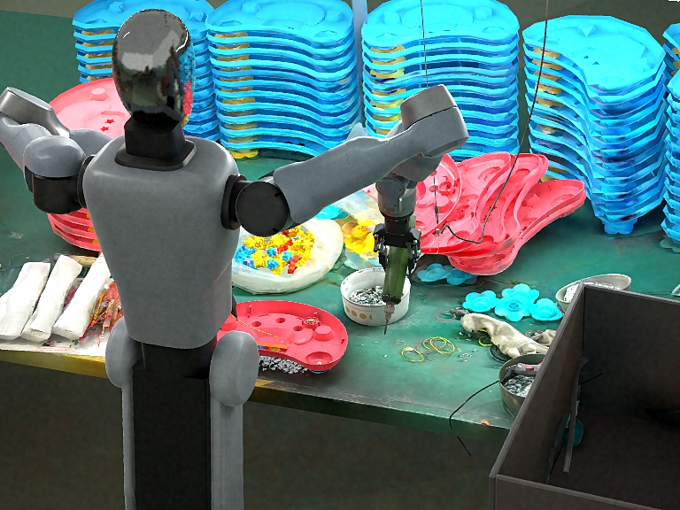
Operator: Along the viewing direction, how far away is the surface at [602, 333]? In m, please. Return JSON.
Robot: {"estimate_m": 4.0}
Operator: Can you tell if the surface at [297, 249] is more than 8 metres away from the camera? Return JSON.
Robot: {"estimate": false}
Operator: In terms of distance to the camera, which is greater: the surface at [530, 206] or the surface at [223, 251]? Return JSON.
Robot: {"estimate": "surface at [530, 206]"}
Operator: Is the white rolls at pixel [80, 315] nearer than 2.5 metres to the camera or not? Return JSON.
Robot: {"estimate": false}
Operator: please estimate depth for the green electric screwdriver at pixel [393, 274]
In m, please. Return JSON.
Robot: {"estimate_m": 4.3}
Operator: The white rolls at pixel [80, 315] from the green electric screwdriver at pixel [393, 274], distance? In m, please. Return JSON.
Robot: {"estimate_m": 0.7}
